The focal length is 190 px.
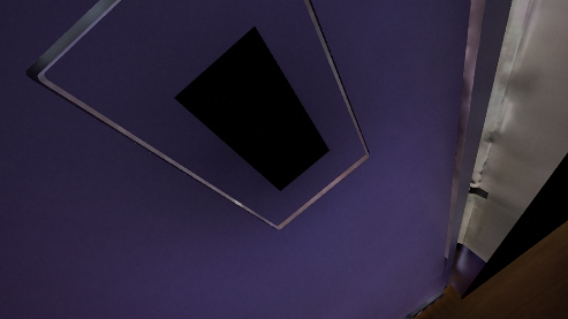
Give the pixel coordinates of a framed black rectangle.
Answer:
(229,97)

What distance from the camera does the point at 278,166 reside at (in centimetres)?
10.2

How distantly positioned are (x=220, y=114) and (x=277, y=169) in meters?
0.041

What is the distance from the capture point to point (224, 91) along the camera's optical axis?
72 millimetres

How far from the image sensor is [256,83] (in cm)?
7.5

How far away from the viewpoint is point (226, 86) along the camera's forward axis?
0.233 feet

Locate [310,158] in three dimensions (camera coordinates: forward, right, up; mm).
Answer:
(108, 15, 1)

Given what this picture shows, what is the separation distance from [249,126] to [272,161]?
2.4 centimetres

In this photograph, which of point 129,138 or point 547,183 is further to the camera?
point 547,183

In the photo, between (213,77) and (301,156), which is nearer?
(213,77)

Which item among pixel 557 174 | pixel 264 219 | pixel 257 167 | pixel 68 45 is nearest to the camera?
pixel 68 45

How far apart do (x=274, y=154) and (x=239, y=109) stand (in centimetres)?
2.9

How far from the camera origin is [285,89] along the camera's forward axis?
0.264ft

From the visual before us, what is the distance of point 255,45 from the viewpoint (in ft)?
0.222

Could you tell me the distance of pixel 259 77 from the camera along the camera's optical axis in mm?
74

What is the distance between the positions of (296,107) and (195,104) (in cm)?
4.2

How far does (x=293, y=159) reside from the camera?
10.3 centimetres

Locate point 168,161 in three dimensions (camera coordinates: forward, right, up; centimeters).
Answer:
(7.7, -4.6, -0.1)
